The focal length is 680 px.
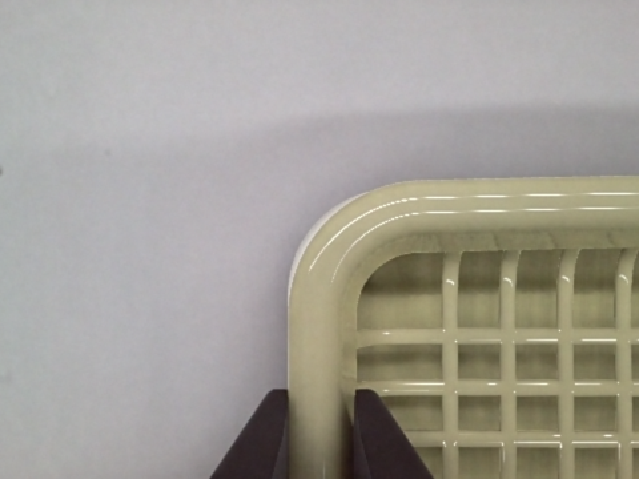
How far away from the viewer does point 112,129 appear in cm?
13.5

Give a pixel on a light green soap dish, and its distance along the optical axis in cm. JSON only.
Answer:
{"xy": [533, 208], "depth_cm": 9.9}

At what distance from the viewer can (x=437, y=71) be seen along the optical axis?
0.442ft

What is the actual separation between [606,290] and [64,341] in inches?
4.24

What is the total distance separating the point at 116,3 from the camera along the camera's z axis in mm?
135

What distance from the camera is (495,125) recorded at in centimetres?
13.5

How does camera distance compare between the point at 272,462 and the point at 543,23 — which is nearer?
the point at 272,462

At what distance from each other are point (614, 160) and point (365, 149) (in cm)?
4.9

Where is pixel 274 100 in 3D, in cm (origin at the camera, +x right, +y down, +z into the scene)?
(-0.9, -2.8, 13.5)

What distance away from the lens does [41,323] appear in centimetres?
13.5

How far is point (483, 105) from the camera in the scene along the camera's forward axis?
0.135m

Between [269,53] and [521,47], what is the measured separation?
0.050m

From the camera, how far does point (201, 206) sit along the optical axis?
135 mm

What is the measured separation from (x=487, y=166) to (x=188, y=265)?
0.063m

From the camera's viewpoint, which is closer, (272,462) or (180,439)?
(272,462)

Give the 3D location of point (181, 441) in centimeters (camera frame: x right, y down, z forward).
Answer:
(-2.8, 4.0, 13.5)

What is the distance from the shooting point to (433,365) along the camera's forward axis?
0.133 m
